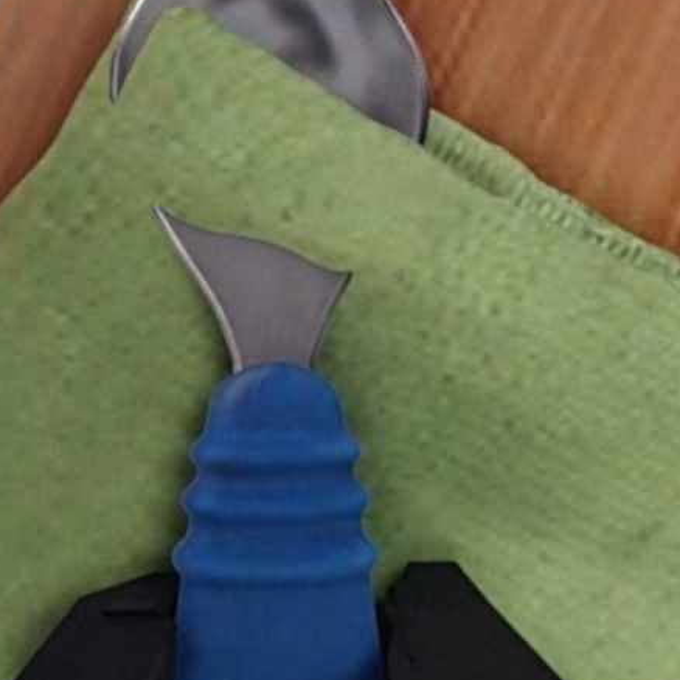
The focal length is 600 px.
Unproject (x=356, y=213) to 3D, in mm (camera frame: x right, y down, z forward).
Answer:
(2, -15, 65)

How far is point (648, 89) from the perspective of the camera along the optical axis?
0.079 metres

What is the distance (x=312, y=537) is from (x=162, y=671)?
18 mm

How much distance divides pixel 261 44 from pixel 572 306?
4.5 cm

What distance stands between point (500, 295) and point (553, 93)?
3.2 cm

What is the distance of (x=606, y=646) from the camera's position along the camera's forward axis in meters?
0.079

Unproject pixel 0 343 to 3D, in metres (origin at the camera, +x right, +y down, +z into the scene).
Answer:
(-0.039, 0.000, 0.067)

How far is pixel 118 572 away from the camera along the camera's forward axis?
73 millimetres

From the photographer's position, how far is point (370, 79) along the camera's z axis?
0.064 metres

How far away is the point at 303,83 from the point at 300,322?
1.03 inches

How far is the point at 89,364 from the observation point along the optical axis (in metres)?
0.068

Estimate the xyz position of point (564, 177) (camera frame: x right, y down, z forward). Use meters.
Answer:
(0.030, -0.023, 0.080)

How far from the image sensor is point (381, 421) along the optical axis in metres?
0.070

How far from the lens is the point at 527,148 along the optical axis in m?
0.079

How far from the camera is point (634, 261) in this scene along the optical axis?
71 mm

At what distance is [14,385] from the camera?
0.225 ft
